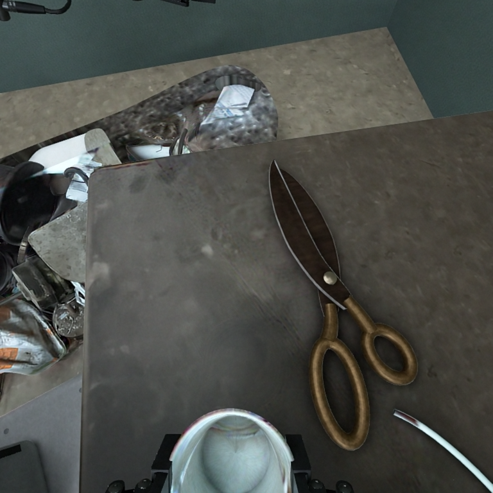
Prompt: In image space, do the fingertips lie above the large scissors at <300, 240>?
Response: No.

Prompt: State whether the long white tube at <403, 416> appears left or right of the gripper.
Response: Right.

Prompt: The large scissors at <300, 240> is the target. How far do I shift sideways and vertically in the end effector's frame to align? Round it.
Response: Right by 6 cm / up by 9 cm.

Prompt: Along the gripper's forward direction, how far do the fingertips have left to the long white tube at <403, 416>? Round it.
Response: Roughly 11 cm.

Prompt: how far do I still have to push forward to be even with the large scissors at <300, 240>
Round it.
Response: Roughly 17 cm.

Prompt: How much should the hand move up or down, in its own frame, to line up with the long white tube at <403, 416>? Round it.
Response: Down by 5 cm.

